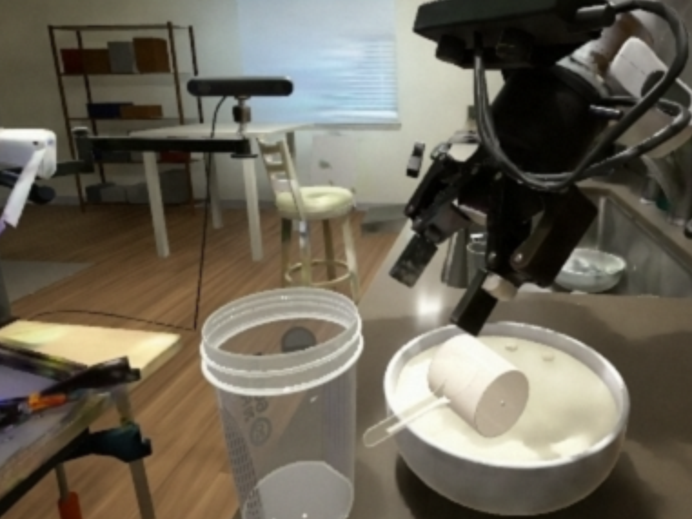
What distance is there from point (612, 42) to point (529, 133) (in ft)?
0.254

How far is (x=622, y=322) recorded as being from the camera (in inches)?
20.49

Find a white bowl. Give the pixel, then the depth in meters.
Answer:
(509, 485), 0.262 meters

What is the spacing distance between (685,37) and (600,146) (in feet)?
0.175

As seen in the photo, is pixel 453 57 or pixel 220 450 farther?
pixel 220 450

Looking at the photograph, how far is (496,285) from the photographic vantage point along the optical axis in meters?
0.271

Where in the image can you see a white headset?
[26,149]

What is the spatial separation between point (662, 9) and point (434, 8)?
0.149m

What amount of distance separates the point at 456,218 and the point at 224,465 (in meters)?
1.633

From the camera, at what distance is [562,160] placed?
0.281m

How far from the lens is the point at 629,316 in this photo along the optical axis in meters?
0.530

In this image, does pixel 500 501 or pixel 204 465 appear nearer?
pixel 500 501

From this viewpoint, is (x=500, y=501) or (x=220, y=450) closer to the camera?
(x=500, y=501)

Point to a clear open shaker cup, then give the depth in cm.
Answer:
[295, 450], 28.3 cm

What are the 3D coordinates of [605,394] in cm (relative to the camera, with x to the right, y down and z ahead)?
(18.3, 9.3, 31.9)

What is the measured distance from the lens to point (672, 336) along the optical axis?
482 millimetres

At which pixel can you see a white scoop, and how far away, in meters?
(505, 389), 0.284 meters

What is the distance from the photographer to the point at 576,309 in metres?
0.559

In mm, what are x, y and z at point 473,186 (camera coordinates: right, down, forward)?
(91, -52, 320)

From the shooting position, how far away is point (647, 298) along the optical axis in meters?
0.569

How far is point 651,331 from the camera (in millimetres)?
496
